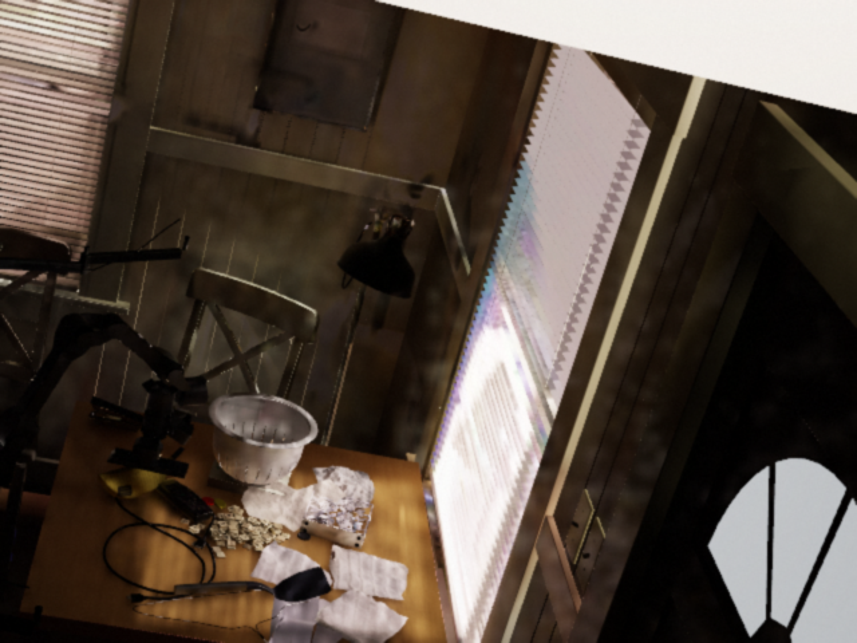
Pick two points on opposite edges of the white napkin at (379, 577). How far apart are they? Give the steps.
True size ≈ 18.2 cm
Opposite edges: (329, 565), (406, 584)
Apparent size = √((406 - 329)² + (584 - 565)²) = 79 px
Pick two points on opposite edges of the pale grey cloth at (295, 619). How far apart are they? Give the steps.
True size ≈ 9.2 cm
Opposite edges: (272, 619), (314, 619)
Apparent size = 314 - 272 = 42 px
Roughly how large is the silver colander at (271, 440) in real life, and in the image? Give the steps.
True size ≈ 23.8 cm
Opposite edges: (213, 440), (313, 440)
Apparent size = 313 - 213 = 100 px
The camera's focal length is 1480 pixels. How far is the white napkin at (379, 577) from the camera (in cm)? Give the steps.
Distance = focal length × true size / apparent size = 1480 × 18.2 / 79 = 341.0 cm
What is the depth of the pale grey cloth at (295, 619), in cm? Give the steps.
Distance = focal length × true size / apparent size = 1480 × 9.2 / 42 = 324.2 cm
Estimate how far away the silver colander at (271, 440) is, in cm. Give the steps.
Distance = focal length × true size / apparent size = 1480 × 23.8 / 100 = 352.2 cm
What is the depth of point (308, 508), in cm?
354.6
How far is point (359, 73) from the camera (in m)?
4.200
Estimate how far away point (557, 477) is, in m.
2.763
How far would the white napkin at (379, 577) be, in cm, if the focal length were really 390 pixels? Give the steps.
Distance = focal length × true size / apparent size = 390 × 18.2 / 79 = 89.8 cm
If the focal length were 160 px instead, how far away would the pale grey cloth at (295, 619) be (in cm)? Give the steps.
Distance = focal length × true size / apparent size = 160 × 9.2 / 42 = 35.0 cm
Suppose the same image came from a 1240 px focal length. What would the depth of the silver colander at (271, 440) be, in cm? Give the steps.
Distance = focal length × true size / apparent size = 1240 × 23.8 / 100 = 295.1 cm
